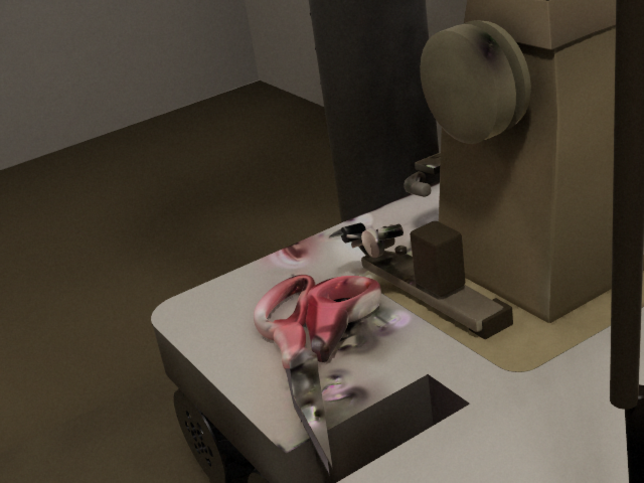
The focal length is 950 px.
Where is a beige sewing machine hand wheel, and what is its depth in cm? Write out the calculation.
Pixel: (480, 57)
Endpoints: (454, 26), (497, 134)
Apparent size = √((497 − 454)² + (134 − 26)²) = 116 px
Physical size ≈ 7.2 cm
Distance from the camera = focal length × physical size ÷ apparent size = 950 × 7.2 ÷ 116 = 59.0 cm
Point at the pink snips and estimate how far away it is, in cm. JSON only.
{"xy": [310, 410], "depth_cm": 58.9}
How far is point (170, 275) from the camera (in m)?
2.31
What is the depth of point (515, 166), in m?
0.63
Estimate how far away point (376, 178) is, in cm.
133.2
